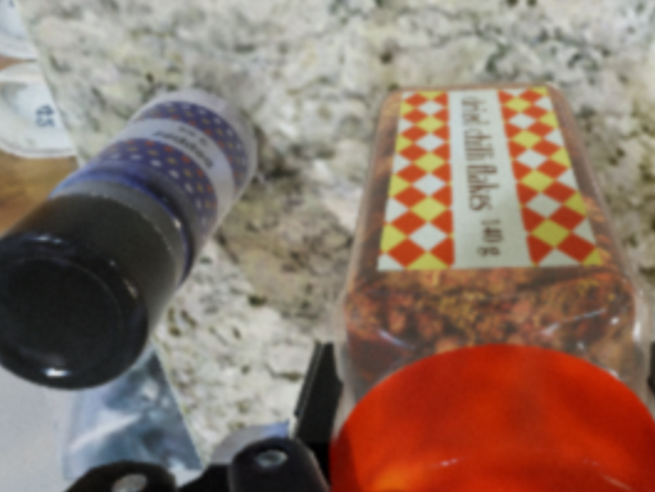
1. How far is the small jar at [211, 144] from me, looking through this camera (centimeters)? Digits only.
25.6
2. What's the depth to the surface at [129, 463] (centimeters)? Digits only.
12.1
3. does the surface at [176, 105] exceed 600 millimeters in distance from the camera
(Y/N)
N
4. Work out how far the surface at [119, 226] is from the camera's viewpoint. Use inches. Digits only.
7.9
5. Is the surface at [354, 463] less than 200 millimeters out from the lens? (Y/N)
Y
